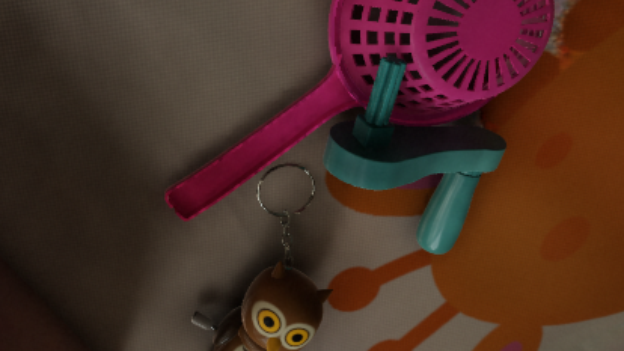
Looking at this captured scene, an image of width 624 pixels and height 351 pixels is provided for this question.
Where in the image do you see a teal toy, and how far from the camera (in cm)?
(360, 154), 17.4 cm

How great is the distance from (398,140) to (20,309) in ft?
0.527

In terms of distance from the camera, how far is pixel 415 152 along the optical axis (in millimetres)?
183

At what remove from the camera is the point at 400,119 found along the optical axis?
0.678 ft

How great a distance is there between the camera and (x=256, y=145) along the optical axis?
7.56 inches

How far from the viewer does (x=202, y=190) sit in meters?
0.193

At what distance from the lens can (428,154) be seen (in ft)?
0.607

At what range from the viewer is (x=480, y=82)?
175mm

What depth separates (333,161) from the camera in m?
0.180

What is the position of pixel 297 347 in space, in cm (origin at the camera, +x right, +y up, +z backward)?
(-0.9, -6.8, -20.6)

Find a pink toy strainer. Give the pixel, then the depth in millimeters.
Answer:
[498, 23], 168 millimeters

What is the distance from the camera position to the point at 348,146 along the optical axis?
17.7 centimetres

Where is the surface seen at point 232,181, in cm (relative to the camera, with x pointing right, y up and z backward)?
(-3.4, -0.1, -19.5)
